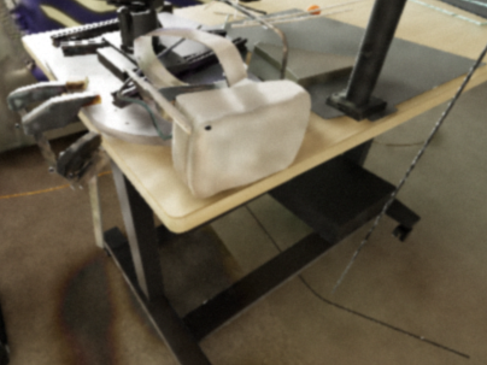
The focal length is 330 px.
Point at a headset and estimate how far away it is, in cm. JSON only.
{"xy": [250, 125], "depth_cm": 30.6}
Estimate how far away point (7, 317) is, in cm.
102.1
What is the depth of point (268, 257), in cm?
119.3
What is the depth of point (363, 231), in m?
1.283
